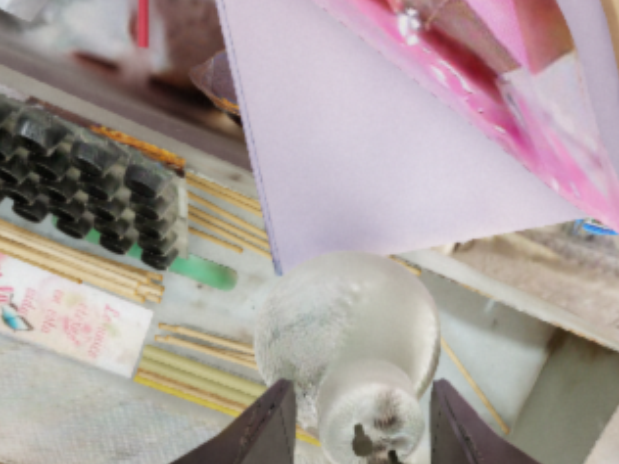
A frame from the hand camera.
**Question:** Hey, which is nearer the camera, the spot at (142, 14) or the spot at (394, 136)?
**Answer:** the spot at (394, 136)

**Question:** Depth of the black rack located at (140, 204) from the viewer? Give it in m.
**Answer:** roughly 0.316 metres

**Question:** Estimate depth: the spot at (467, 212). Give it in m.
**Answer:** roughly 0.207 metres

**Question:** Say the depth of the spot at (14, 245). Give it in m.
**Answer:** roughly 0.375 metres

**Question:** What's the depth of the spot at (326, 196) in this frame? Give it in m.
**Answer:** roughly 0.207 metres

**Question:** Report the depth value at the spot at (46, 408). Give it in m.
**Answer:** roughly 0.353 metres

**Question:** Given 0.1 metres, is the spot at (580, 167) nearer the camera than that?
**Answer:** no

